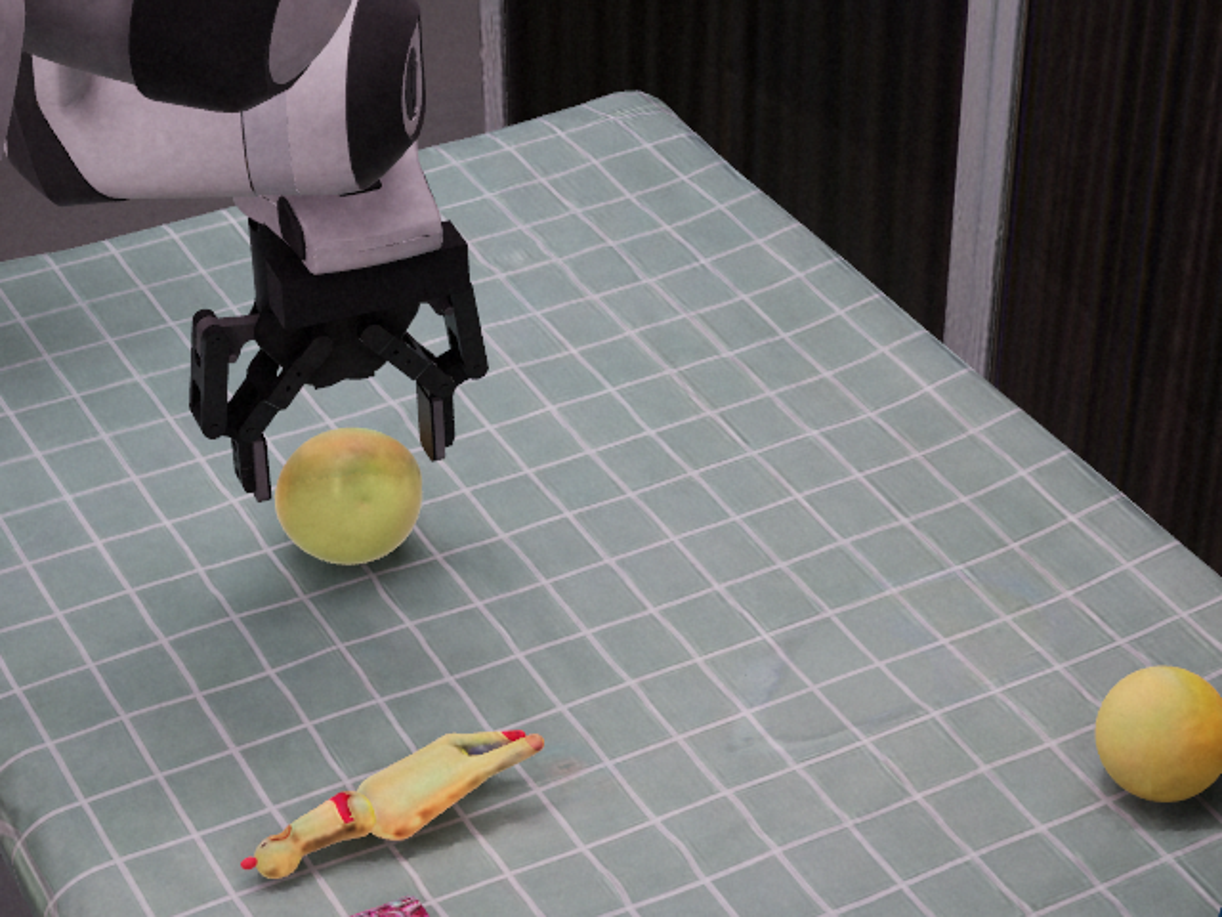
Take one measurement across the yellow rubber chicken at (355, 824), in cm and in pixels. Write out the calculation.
True size ≈ 14.2 cm
Endpoints: (263, 876), (525, 731)
Size in pixels = √((525 − 263)² + (876 − 731)²) = 299 px
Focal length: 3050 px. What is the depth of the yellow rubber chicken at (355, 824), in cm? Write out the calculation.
Distance = focal length × true size ÷ size in pixels = 3050 × 14.2 ÷ 299 = 144.8 cm
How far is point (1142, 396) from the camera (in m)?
1.877
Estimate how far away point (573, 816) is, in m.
1.425
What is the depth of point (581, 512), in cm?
162.2
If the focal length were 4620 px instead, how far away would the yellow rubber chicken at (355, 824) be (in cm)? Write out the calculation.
Distance = focal length × true size ÷ size in pixels = 4620 × 14.2 ÷ 299 = 219.4 cm
